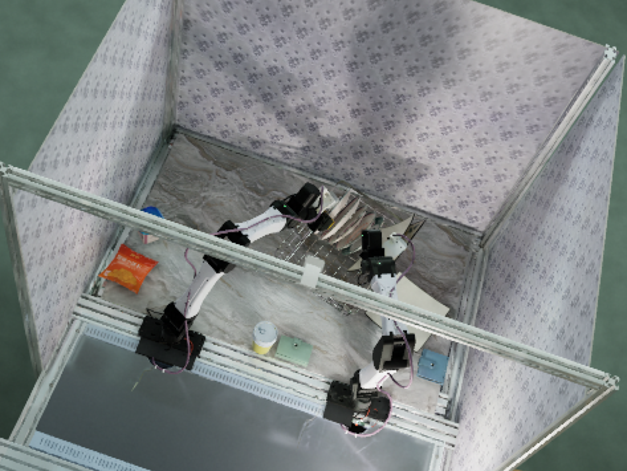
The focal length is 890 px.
What's the z-distance of the green rectangular case @ column 292, row 352 from the camera?
It's 2.77 m away.
What is the distance between the camera and pixel column 74, row 102?
Around 2.03 m.
Ranking the blue rectangular case @ column 435, row 369 and pixel column 619, row 402 by distance from the camera, which comes out farther?
The more distant is pixel column 619, row 402.
Say the depth of pixel column 397, row 173.
3.06 m or so.
Is the camera closer to pixel column 15, row 378 than to pixel column 204, row 273?
nope
How far does pixel column 158, row 273 lie from the point of view of this shot?
Maybe 2.84 m.
How far is pixel column 314, row 114 from where the picture was taken?
Depth: 2.93 m.
